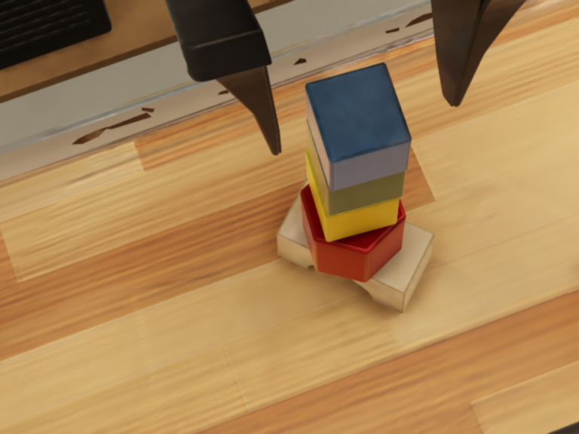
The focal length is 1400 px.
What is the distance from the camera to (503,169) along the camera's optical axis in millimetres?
628

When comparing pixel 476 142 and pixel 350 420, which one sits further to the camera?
pixel 476 142

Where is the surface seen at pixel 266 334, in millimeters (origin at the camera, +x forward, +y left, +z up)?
(606, 10, -51)

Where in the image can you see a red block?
[349, 252]

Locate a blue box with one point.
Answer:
(335, 109)

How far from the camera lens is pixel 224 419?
1.947 feet

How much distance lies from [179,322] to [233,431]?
0.054 m

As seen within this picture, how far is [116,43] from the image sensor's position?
1.068 meters

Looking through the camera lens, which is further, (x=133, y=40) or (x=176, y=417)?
(x=133, y=40)

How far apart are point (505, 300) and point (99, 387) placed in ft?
0.588

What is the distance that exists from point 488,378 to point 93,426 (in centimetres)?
16.9

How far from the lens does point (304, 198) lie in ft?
1.809

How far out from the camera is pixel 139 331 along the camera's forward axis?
0.608 m

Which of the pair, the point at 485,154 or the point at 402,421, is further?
the point at 485,154

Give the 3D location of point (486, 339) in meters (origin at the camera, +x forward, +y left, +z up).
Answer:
(0.601, -0.085, -0.053)

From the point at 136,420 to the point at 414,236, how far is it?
14.1cm

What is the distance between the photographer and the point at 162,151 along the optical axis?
25.08 inches

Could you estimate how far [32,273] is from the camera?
0.619m

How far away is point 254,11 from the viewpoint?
3.546ft
